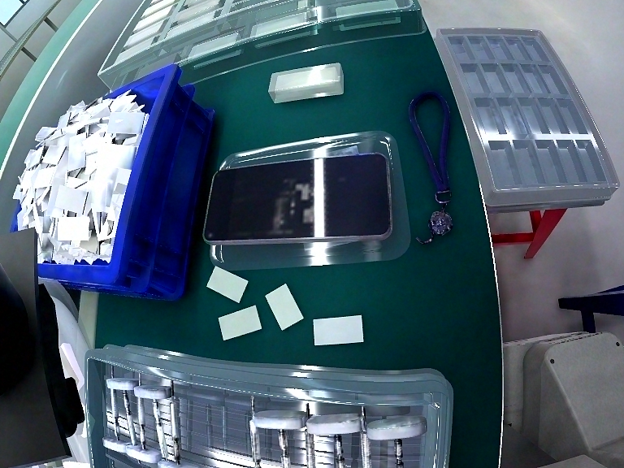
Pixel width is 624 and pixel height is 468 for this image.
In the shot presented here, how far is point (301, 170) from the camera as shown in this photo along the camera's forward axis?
0.275 m

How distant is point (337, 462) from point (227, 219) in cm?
21.7

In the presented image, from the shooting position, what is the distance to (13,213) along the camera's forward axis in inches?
18.44

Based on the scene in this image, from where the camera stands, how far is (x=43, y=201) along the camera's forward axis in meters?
0.235

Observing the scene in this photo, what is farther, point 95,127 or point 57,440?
point 95,127

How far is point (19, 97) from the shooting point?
79.6cm

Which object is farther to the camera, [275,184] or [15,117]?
[15,117]

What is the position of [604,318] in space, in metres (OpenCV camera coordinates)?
(0.976, 0.280, 0.703)

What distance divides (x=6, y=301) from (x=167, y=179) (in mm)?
211

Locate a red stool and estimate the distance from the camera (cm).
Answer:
(537, 237), 71.1 cm

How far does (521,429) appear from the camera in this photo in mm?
516

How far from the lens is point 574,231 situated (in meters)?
0.825

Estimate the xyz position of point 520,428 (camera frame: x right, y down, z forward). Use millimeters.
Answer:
(480, 448, 517)

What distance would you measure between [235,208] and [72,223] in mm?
153

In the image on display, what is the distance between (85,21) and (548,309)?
6.386ft

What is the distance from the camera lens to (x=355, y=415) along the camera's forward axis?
0.576 feet

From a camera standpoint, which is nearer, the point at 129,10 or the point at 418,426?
the point at 418,426

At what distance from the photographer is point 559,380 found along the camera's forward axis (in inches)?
16.49

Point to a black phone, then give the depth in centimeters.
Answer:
(242, 196), 28.3 centimeters
